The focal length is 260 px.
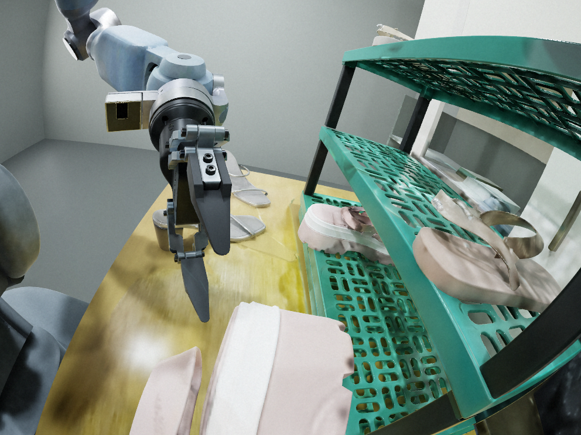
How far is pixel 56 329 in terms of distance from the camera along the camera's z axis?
0.348 metres

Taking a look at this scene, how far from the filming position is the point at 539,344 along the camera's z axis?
2.98 inches

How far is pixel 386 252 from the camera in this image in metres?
0.494

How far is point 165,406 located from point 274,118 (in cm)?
188.2

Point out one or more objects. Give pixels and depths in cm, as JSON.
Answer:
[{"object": "pink platform sandal", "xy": [296, 359], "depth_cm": 10.5}, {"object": "grey heeled sandal", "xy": [245, 223], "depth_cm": 61.7}, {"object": "green shoe rack", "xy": [467, 379], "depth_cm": 11.0}]

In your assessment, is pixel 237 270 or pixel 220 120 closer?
pixel 220 120

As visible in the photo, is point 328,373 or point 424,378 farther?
point 424,378

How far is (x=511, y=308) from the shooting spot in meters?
0.167

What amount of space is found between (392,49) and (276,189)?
1.954ft

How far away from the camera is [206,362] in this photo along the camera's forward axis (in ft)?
1.056

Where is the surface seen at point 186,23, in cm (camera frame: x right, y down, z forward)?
(-70.3, -133.0, 134.3)

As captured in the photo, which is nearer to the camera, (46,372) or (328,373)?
(328,373)

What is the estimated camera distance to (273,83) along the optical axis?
1641mm

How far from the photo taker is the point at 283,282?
0.502 metres

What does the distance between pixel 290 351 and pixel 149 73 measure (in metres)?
0.388

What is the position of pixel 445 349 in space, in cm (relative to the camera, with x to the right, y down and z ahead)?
(10.3, 8.7, 13.7)

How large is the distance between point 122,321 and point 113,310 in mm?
28

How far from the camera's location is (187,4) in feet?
4.161
